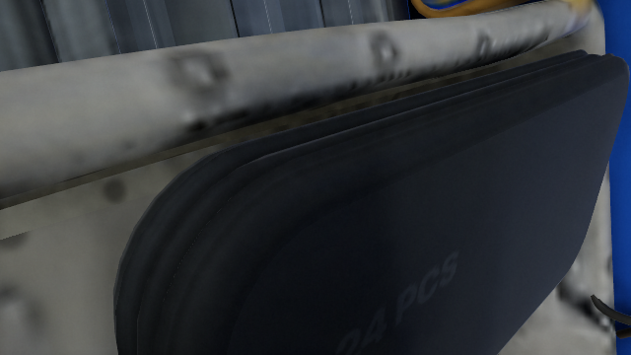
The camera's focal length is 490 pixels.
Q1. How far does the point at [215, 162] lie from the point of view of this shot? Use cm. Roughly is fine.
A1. 7 cm

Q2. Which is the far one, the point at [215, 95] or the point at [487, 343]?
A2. the point at [487, 343]

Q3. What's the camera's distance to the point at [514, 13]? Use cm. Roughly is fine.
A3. 16 cm

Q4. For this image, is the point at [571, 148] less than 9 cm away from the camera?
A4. no

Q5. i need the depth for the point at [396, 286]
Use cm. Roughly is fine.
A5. 9 cm

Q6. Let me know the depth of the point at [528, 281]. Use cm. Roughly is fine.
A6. 17 cm

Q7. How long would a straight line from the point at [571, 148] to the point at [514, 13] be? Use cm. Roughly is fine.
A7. 5 cm

